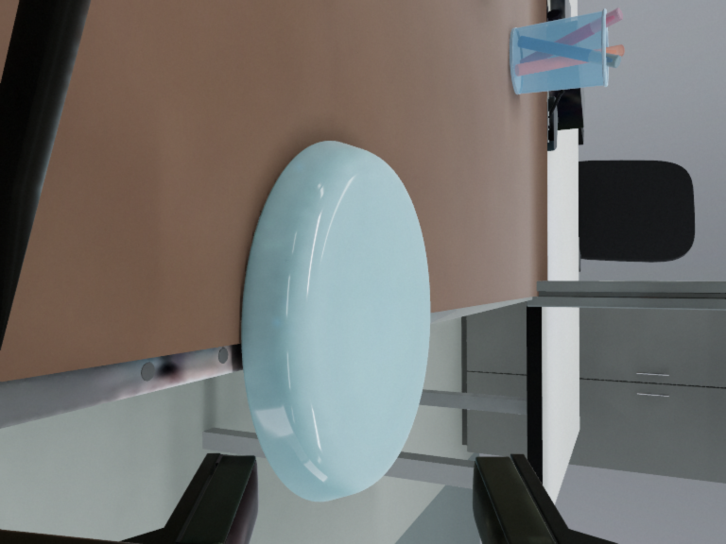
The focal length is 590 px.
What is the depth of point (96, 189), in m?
0.170
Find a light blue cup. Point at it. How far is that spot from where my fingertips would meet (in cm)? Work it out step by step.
Where the fingertips would meet: pixel (365, 466), depth: about 19.9 cm
Light blue cup: pixel (560, 52), depth: about 71.6 cm
Ahead = object depth - fingertip depth = 71.6 - 19.9 = 51.7 cm
Right of the fingertips: about 23.7 cm
Down from the fingertips: about -33.0 cm
Total distance = sqrt(ahead^2 + right^2 + down^2) = sqrt(51.7^2 + 23.7^2 + (-33.0)^2) = 65.8 cm
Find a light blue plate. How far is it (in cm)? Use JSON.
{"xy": [320, 241], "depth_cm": 24.5}
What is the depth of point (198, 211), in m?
0.210
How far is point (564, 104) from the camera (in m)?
1.093
